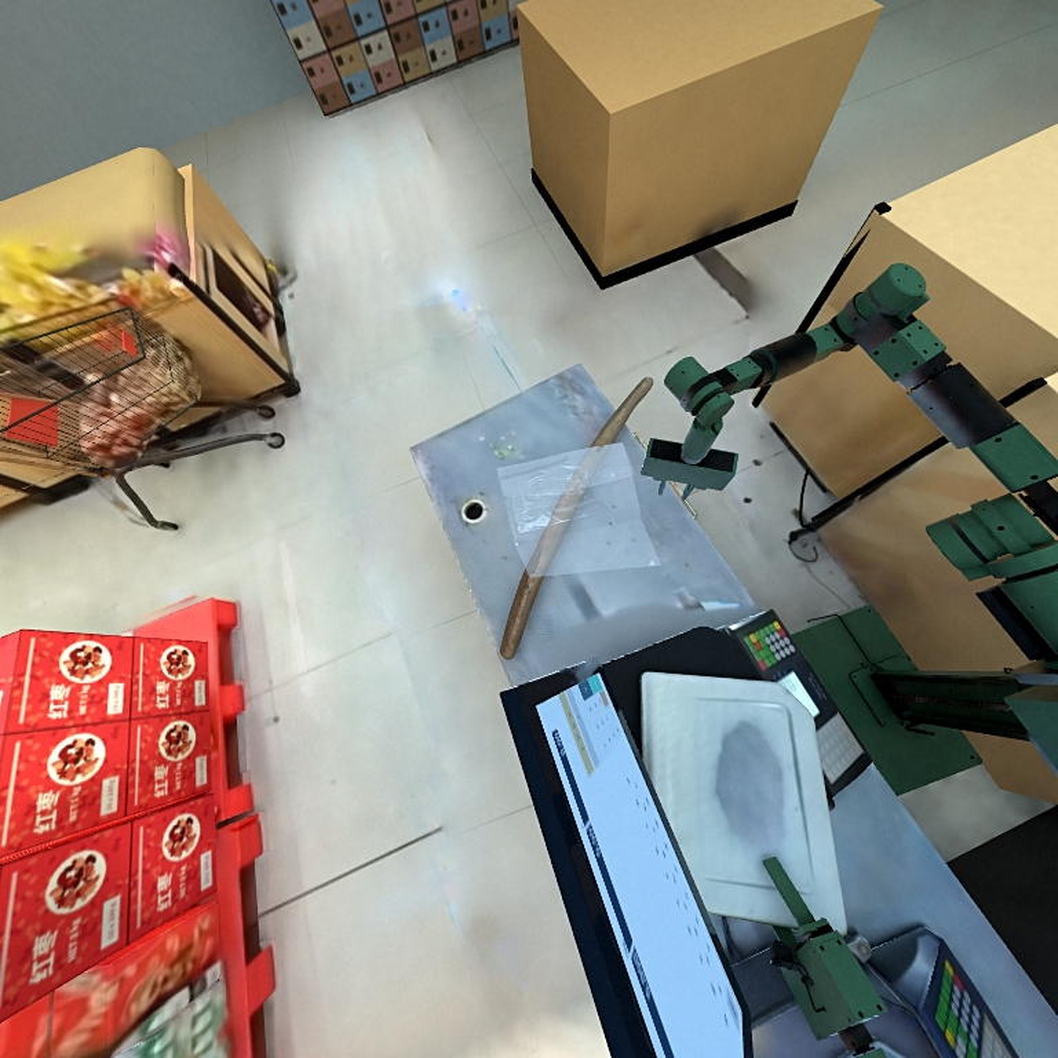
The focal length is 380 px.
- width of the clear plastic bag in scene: 0.34 m.
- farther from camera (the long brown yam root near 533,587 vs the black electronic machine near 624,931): The long brown yam root.
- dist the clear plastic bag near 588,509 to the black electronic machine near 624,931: 0.77 m.
